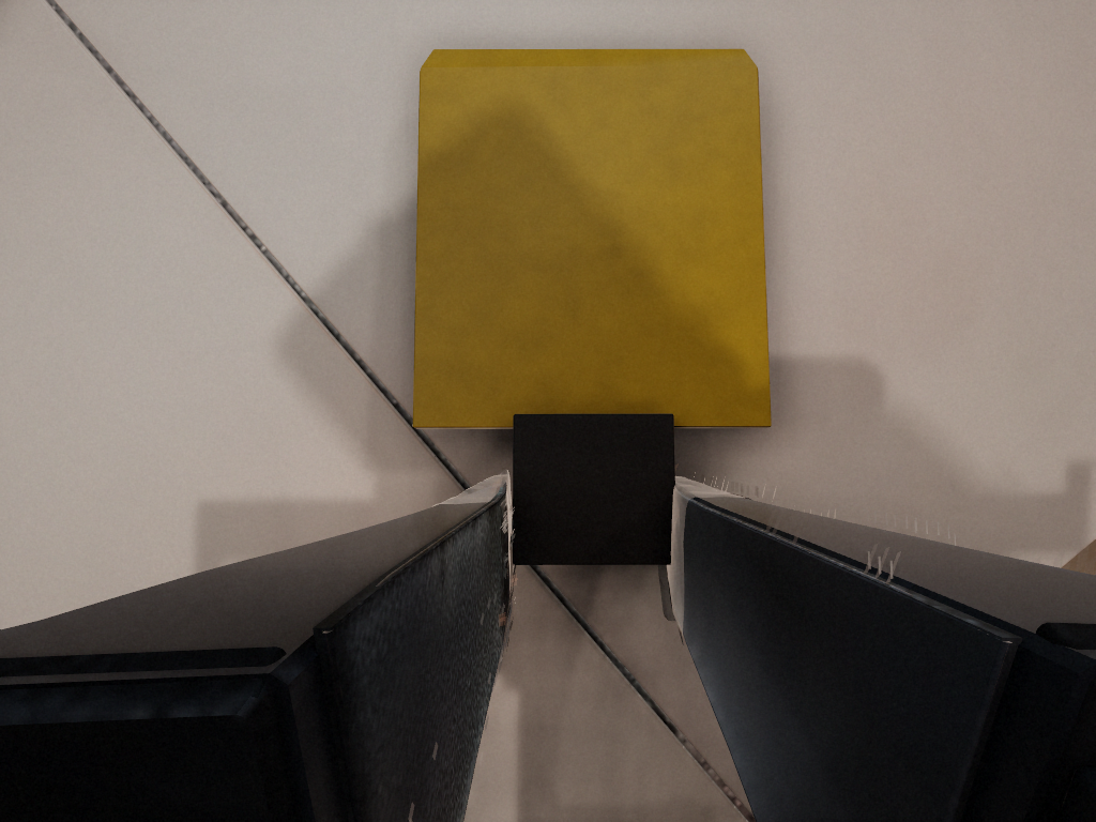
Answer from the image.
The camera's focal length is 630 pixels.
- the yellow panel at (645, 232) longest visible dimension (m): 0.089
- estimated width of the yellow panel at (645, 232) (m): 0.060
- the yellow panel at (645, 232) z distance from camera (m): 0.107
